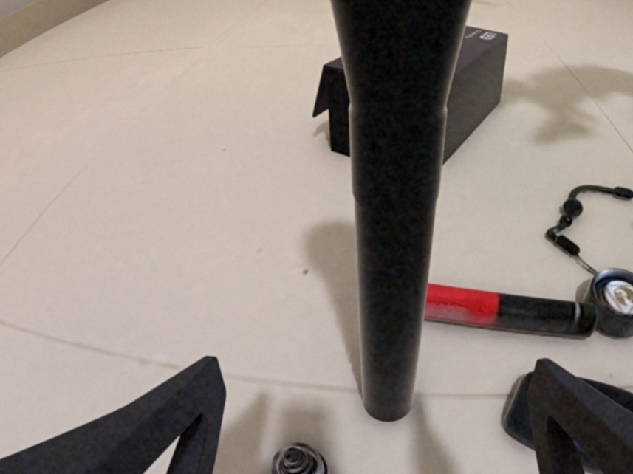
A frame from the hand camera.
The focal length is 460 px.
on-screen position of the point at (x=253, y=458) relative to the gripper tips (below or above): Below.
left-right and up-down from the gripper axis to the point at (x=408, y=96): 8 mm to the right; 63 mm up.
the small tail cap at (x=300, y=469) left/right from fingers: 35 mm to the left.
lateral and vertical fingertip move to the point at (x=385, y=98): 2 mm to the right; 62 mm up.
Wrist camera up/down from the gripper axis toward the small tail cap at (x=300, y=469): Down.
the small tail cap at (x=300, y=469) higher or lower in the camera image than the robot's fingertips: Lower.
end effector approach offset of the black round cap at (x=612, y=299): 141 mm.
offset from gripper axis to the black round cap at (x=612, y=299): 152 mm to the right; 80 mm down.
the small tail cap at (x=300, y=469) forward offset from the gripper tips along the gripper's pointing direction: 38 mm.
